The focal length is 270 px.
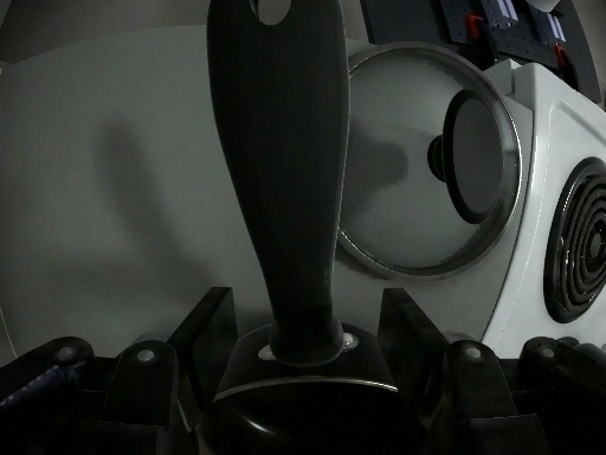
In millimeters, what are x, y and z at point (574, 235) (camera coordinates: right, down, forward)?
(257, 7, 161)

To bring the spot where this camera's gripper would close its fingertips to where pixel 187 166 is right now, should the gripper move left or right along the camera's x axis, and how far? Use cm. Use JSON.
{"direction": "left", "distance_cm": 7.5}

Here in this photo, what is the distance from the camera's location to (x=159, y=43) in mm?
139

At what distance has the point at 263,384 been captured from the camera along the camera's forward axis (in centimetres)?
10.2

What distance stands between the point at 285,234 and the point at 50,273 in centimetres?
26.1

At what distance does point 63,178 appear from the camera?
156mm

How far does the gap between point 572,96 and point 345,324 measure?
297mm

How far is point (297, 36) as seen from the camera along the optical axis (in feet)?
0.143

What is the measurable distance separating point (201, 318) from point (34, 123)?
0.264 m

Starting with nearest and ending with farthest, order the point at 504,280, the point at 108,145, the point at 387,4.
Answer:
the point at 108,145, the point at 504,280, the point at 387,4

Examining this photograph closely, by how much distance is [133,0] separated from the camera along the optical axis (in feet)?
2.839

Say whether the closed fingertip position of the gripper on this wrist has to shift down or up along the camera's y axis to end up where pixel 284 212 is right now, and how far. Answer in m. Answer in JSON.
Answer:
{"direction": "up", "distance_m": 0.033}

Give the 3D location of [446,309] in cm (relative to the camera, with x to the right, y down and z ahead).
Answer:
(10.8, 6.2, 17.6)

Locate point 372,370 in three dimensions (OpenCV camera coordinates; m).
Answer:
(0.034, 0.069, 0.115)

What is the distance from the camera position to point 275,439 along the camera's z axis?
186 millimetres

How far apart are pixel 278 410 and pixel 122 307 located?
0.154 meters

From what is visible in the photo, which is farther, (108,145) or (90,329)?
(90,329)

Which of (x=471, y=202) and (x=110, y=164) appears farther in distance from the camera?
(x=110, y=164)

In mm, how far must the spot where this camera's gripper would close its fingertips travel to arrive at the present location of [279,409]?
159

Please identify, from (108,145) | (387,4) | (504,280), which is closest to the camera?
(108,145)

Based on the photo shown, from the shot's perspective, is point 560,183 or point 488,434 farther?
point 560,183

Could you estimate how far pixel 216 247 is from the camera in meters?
0.166

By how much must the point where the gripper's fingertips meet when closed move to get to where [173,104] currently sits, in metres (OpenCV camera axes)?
(-0.086, -0.110, 0.059)

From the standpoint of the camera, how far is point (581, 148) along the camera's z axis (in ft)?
0.511

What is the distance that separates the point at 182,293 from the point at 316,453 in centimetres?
17.9

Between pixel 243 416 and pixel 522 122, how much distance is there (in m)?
0.330

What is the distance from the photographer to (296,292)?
74 millimetres
